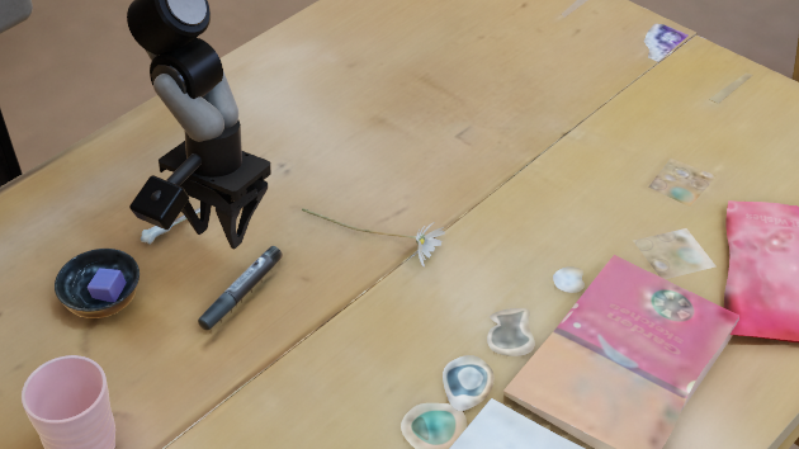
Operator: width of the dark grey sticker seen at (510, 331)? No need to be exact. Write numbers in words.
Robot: Five centimetres.
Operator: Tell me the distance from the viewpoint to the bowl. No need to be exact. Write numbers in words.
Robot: One hundred thirty-two centimetres.
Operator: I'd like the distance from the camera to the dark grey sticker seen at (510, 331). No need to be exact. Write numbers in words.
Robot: One hundred twenty-eight centimetres.
